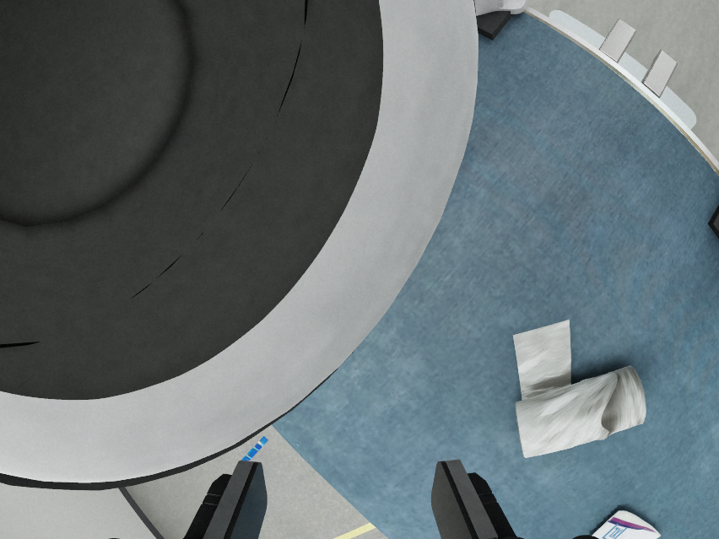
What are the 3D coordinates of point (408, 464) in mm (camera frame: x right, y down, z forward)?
(70, 267, 408)

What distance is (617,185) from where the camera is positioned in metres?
0.284

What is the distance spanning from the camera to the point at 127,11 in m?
0.066

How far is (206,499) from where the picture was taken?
0.240ft

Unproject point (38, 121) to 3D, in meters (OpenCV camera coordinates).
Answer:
(-0.096, -0.047, 0.062)

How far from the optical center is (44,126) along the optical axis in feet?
0.213

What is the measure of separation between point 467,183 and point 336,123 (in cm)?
31.1

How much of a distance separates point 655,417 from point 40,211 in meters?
0.545

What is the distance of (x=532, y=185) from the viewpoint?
32.4cm

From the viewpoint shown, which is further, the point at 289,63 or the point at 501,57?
the point at 501,57

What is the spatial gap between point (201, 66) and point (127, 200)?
0.055 metres

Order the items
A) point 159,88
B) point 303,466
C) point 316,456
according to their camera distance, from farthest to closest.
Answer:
point 303,466 > point 316,456 > point 159,88

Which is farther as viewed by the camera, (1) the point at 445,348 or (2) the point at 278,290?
(1) the point at 445,348

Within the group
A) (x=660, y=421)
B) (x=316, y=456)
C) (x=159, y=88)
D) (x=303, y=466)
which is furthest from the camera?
(x=303, y=466)

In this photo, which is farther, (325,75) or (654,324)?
(654,324)

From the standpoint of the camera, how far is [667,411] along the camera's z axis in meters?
0.263

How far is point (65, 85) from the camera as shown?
2.53 inches

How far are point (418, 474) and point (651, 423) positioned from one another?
32.1 cm

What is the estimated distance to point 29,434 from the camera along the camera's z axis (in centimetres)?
1.0

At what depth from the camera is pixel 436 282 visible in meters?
0.377

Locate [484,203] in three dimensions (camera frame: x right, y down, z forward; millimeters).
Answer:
(137, -73, 348)

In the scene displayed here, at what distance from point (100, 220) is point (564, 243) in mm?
381

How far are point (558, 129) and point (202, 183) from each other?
362 mm
